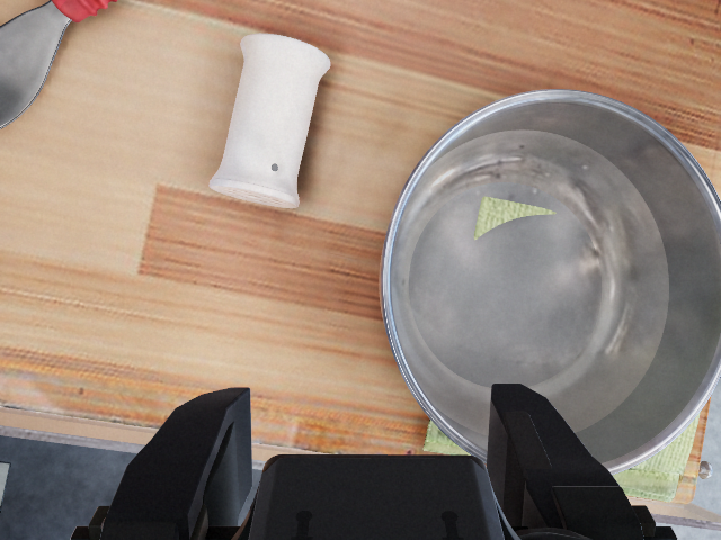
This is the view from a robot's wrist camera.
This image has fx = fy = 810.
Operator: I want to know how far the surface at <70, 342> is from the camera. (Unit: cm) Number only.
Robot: 26.8
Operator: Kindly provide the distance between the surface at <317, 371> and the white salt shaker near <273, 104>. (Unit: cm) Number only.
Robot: 9.4
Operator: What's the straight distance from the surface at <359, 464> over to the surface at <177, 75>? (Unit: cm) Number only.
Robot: 20.8
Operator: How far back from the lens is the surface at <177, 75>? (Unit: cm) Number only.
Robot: 27.7
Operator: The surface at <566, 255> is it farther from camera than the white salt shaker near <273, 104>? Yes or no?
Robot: Yes
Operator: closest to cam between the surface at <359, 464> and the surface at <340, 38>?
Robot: surface at <359, 464>
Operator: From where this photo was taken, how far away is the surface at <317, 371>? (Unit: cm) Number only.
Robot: 28.6
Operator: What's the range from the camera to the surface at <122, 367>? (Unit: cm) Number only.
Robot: 27.1
